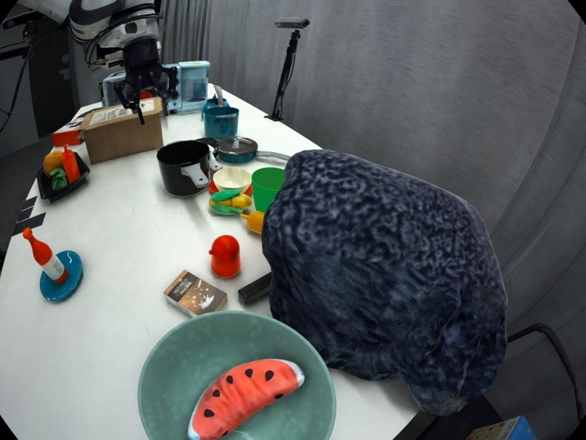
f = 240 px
distance from camera to the black pot near 193,168 - 412 mm
the watermelon slice toy near 246,387 compared to the red rounded toy near 226,267, nearer - The watermelon slice toy
the dark blue fuzzy cushion near 352,275 depth (from camera) - 215 mm
deeper object, the point at 558,275 vs the point at 284,216 - The point at 558,275
the point at 373,2 depth estimate - 599 mm
camera range to the point at 179,209 - 437 mm
